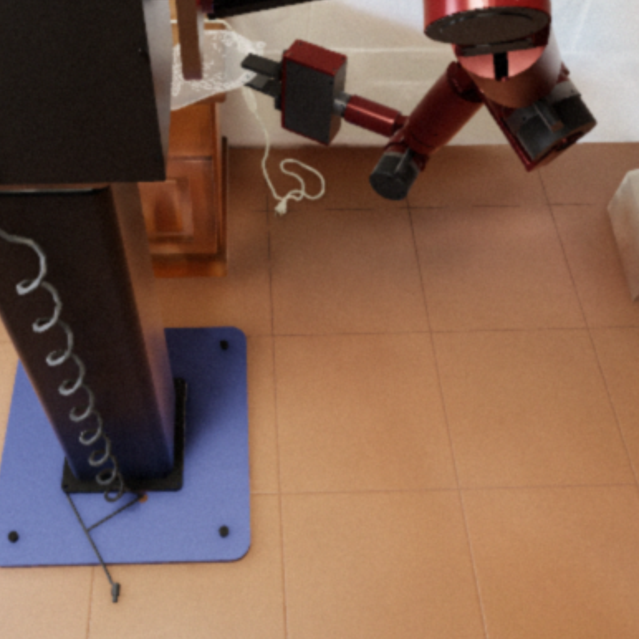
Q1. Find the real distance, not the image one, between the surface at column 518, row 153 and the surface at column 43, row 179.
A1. About 53.5 centimeters

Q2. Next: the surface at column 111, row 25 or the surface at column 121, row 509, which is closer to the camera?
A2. The surface at column 111, row 25

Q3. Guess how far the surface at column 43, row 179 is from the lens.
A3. About 73.0 centimeters

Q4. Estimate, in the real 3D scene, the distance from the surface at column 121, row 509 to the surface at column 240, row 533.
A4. About 19.8 centimeters

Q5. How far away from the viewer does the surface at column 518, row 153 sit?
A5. About 95.8 centimeters

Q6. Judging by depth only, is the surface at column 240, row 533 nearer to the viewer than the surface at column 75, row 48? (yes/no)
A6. No

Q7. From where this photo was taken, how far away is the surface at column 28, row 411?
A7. About 146.3 centimeters

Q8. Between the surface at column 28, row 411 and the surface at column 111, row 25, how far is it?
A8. About 102.0 centimeters

